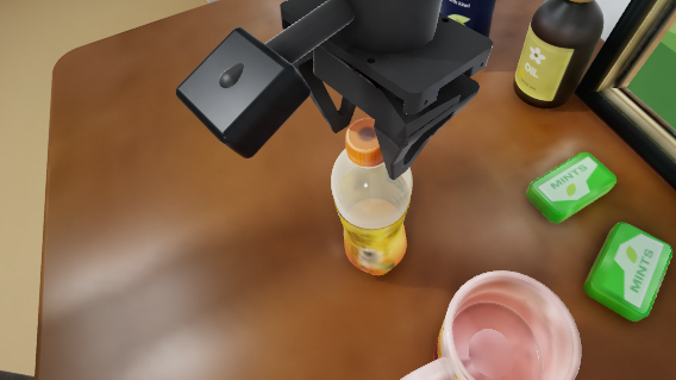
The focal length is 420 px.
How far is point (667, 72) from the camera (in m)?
0.45
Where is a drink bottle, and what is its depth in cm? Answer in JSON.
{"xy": [369, 224], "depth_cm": 33.5}
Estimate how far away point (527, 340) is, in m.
0.38
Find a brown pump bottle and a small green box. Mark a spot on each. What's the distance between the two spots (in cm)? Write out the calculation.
Brown pump bottle: pixel (546, 67), depth ≈ 48.8 cm
Small green box: pixel (592, 181), depth ≈ 45.5 cm
Offset across the image ≈ 13.3 cm
Depth offset = 48.8 - 45.5 = 3.3 cm
Straight-line distance = √(offset across the image² + depth offset²) = √(13.3² + 3.3²) = 13.7 cm
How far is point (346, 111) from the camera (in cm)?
30.3
